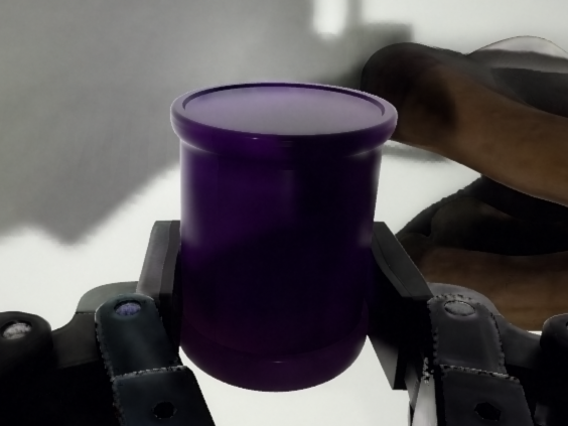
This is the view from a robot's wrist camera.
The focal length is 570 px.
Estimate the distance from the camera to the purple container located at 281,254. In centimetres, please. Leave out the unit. 11.0
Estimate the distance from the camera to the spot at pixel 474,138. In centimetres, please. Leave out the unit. 18.2
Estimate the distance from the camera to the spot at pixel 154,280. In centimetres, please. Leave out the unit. 11.4
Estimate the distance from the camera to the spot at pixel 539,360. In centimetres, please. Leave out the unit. 10.5
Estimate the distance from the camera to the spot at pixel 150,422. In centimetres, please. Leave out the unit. 7.1
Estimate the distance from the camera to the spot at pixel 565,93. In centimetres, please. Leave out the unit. 21.5
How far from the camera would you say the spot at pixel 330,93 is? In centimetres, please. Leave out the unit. 13.4
